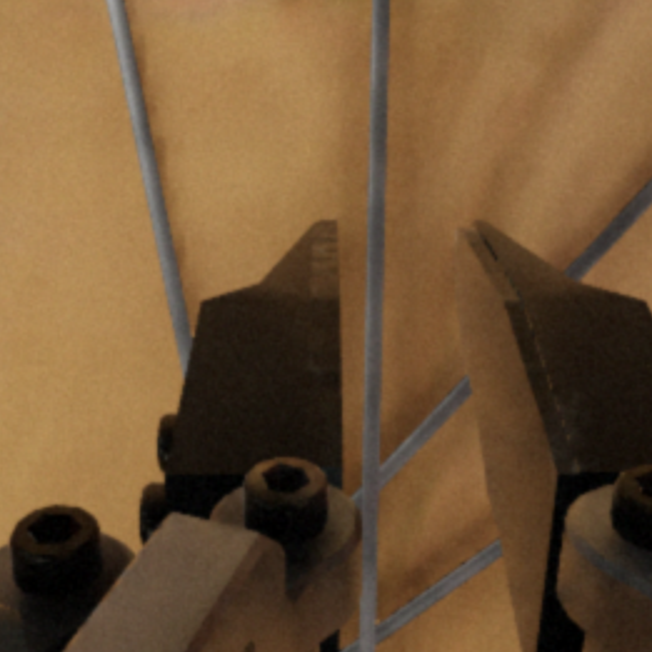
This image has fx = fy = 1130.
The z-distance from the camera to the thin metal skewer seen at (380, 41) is 0.153 meters.
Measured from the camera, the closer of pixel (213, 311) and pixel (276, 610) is pixel (276, 610).
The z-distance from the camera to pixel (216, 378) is 0.088 meters.
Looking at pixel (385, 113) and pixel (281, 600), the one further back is pixel (385, 113).
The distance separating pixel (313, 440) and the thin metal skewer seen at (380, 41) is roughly 0.087 meters.
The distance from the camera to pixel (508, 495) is 0.097 meters.
